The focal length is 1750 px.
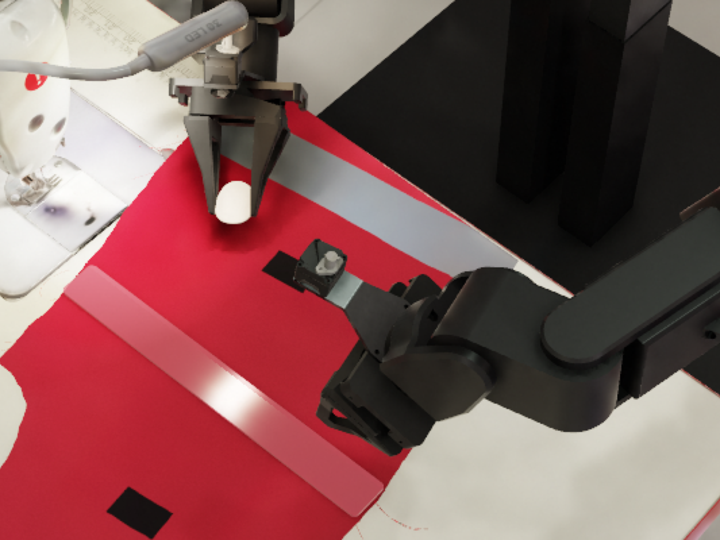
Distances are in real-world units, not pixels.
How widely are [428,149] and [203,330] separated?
0.82m

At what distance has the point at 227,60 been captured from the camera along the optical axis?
1.27m

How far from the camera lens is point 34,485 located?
1278mm

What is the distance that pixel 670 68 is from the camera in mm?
2190

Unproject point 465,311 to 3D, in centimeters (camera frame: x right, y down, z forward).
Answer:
(6.4, 2.5, 105.7)

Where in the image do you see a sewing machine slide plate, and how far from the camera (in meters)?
(76, 215), 1.416 meters

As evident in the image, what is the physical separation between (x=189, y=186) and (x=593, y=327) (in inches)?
19.71

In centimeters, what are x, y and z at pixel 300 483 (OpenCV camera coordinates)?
(-4.3, 15.6, 127.6)

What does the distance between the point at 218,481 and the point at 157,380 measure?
100mm

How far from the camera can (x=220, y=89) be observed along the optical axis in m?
1.28

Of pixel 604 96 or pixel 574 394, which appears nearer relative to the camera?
pixel 574 394

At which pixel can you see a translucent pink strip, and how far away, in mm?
(287,435), 1296 mm

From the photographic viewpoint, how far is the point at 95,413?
1312 millimetres

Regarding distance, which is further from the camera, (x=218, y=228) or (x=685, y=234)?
(x=218, y=228)

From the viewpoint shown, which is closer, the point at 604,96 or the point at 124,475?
the point at 124,475

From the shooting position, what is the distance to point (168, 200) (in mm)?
1425

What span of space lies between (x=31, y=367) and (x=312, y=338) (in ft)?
0.71

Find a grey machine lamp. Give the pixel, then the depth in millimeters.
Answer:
(154, 50), 1174 millimeters

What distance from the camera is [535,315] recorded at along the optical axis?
1050mm

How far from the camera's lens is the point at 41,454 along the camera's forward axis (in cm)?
129.3
